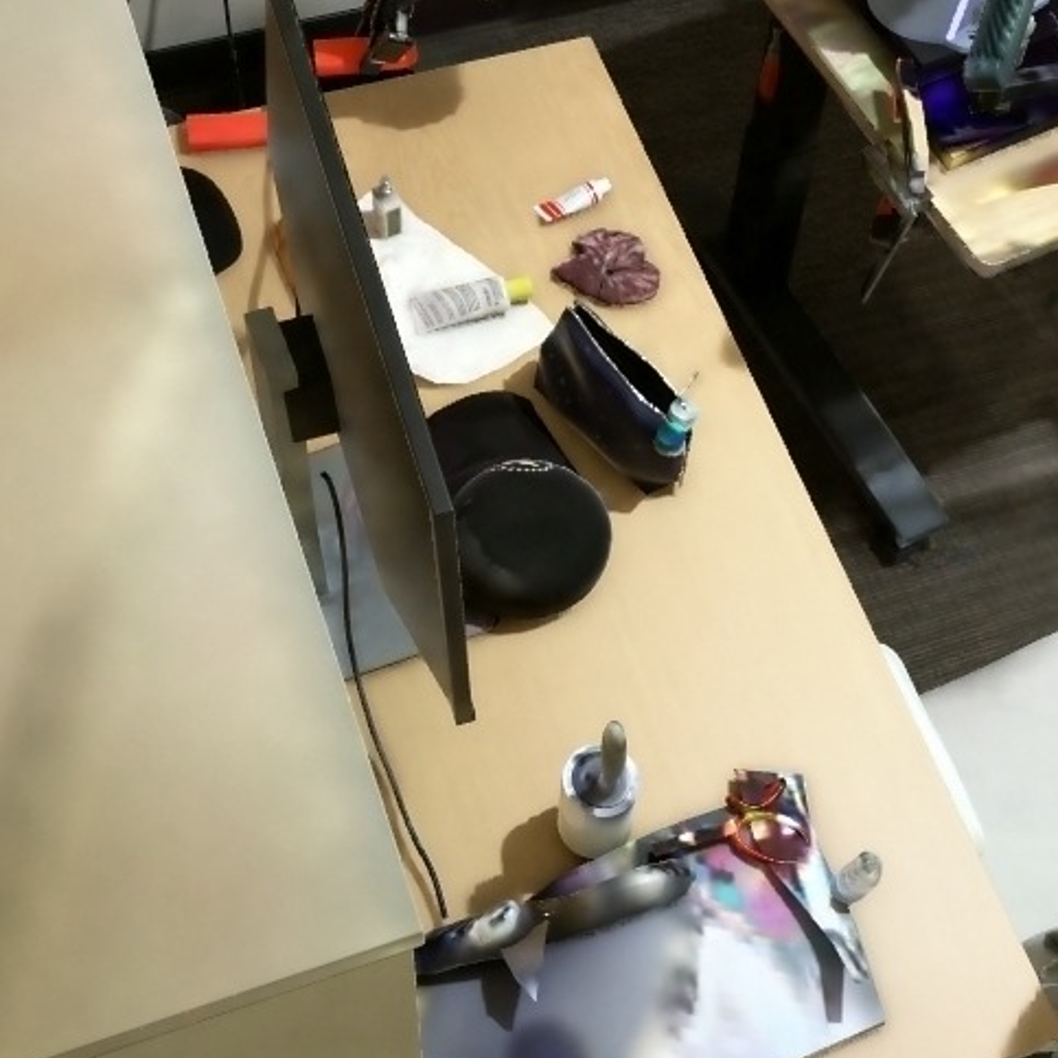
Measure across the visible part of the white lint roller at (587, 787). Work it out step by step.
Physical span ≈ 6.5 cm
Edge pixels: (560, 784), (636, 793)
Span in pixels = sqrt((636 - 560)^2 + (793 - 784)^2) = 77 px
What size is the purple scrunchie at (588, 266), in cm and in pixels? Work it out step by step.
Physical span ≈ 9.8 cm
Edge pixels: (574, 251), (658, 283)
Span in pixels = sqrt((658 - 574)^2 + (283 - 251)^2) = 90 px
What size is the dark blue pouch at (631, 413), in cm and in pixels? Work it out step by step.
Physical span ≈ 19.3 cm
Edge pixels: (547, 336), (687, 465)
Span in pixels = sqrt((687 - 547)^2 + (465 - 336)^2) = 190 px
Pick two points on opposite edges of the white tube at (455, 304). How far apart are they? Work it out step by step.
Physical span ≈ 10.1 cm
Edge pixels: (414, 314), (508, 293)
Span in pixels = sqrt((508 - 414)^2 + (314 - 293)^2) = 96 px
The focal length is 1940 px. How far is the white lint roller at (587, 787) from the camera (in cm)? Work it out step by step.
Distance = focal length * physical span / span in pixels = 1940 * 6.5 / 77 = 163.8 cm
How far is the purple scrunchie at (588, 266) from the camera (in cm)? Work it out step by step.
Distance = focal length * physical span / span in pixels = 1940 * 9.8 / 90 = 211.2 cm
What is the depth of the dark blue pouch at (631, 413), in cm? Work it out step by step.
Distance = focal length * physical span / span in pixels = 1940 * 19.3 / 190 = 197.1 cm
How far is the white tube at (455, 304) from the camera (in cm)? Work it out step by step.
Distance = focal length * physical span / span in pixels = 1940 * 10.1 / 96 = 204.1 cm
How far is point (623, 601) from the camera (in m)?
1.863
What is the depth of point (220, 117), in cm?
211.6
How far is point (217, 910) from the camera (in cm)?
90.3
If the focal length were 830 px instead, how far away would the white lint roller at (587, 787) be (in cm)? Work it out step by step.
Distance = focal length * physical span / span in pixels = 830 * 6.5 / 77 = 70.1 cm
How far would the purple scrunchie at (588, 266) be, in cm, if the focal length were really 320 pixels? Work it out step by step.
Distance = focal length * physical span / span in pixels = 320 * 9.8 / 90 = 34.8 cm
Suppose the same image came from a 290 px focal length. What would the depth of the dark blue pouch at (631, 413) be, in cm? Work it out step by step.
Distance = focal length * physical span / span in pixels = 290 * 19.3 / 190 = 29.5 cm
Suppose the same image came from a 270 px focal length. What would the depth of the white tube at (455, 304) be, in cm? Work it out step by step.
Distance = focal length * physical span / span in pixels = 270 * 10.1 / 96 = 28.4 cm
